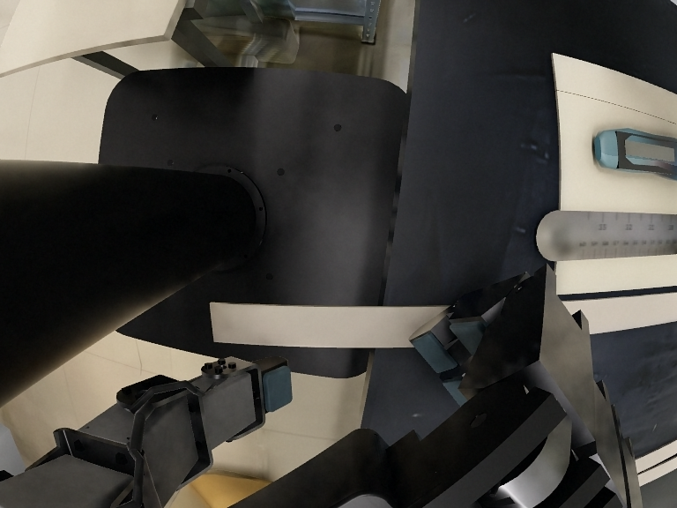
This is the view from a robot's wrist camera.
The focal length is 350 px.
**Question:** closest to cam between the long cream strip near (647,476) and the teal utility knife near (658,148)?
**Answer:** The teal utility knife.

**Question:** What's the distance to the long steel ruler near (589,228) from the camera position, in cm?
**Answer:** Roughly 17.1 centimetres.

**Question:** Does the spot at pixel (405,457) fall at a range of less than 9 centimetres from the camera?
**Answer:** Yes.

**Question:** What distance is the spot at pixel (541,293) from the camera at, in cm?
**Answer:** Roughly 8.2 centimetres.

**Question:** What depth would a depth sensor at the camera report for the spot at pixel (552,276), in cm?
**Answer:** Roughly 9.4 centimetres.

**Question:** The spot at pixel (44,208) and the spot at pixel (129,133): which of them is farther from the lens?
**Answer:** The spot at pixel (129,133).

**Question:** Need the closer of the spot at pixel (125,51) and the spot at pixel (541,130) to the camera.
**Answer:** The spot at pixel (541,130).

